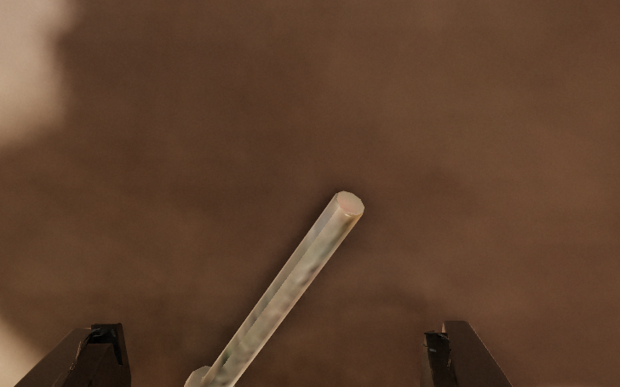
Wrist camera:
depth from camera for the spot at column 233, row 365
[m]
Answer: 0.111
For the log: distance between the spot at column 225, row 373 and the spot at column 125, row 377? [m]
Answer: 0.013
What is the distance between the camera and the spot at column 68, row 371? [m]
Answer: 0.093
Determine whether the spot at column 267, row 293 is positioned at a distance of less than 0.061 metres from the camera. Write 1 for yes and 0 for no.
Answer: 0
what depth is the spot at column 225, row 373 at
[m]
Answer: 0.113
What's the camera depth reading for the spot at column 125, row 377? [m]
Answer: 0.105
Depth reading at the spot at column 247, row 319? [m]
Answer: 0.109
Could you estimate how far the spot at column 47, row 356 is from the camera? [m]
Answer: 0.096
